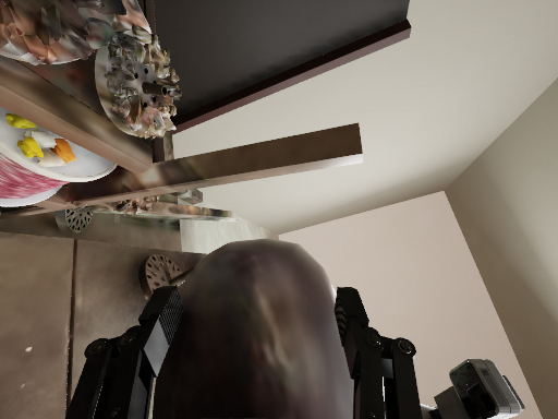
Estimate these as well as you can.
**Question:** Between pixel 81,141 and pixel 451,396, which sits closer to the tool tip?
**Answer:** pixel 81,141

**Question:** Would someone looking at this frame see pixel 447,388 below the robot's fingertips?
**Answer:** yes

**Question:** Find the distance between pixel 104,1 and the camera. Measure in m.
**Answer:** 0.192

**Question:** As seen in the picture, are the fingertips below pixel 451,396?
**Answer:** no

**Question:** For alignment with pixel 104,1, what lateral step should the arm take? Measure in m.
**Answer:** left by 0.123

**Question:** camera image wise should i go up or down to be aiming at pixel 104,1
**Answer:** up

